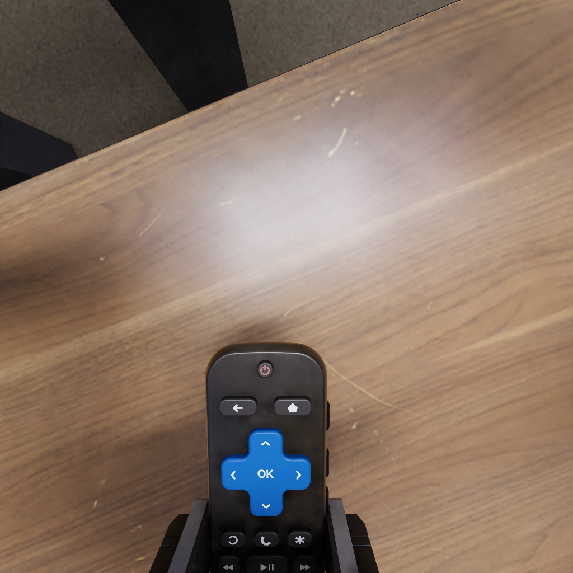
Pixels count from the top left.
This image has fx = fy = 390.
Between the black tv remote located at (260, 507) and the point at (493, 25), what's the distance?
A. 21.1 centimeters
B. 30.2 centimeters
B
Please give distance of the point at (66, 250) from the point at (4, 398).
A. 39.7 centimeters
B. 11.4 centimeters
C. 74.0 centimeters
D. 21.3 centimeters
B
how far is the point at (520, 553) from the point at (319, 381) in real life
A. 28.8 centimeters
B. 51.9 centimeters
A
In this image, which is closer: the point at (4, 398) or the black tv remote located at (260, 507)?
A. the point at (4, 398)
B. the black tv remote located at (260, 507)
B
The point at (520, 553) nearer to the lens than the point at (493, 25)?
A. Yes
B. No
B
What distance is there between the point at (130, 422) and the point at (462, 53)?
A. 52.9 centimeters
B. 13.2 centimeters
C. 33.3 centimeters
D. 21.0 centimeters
C
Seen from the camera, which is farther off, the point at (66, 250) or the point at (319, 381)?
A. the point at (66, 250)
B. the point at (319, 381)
A
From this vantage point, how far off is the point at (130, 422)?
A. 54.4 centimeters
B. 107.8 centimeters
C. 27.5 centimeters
C
